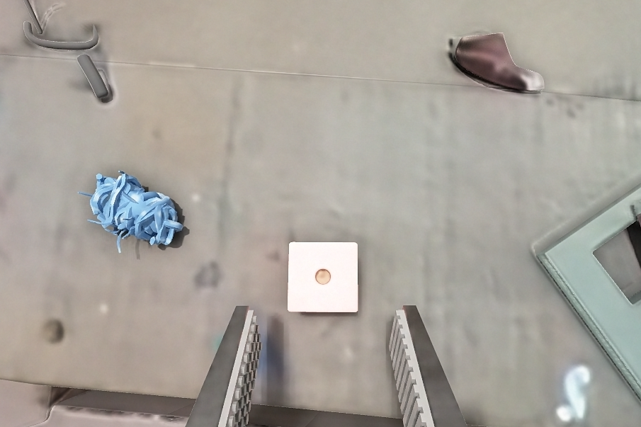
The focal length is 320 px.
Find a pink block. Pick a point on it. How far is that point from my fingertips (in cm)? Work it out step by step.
Where the fingertips would meet: pixel (326, 326), depth ~ 12.6 cm
Pink block: pixel (321, 270), depth ~ 14.0 cm
Ahead = object depth - fingertip depth = 14.0 - 12.6 = 1.4 cm
Right of the fingertips ~ -0.2 cm
Down from the fingertips ~ -2.0 cm
Straight-line distance = sqrt(ahead**2 + right**2 + down**2) = sqrt(1.4**2 + (-0.2)**2 + (-2.0)**2) = 2.4 cm
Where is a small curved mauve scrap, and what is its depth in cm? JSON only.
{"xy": [484, 54], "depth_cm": 17.4}
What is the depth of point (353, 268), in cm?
13.5
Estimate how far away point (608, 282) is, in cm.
15.6
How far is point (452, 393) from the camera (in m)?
0.091
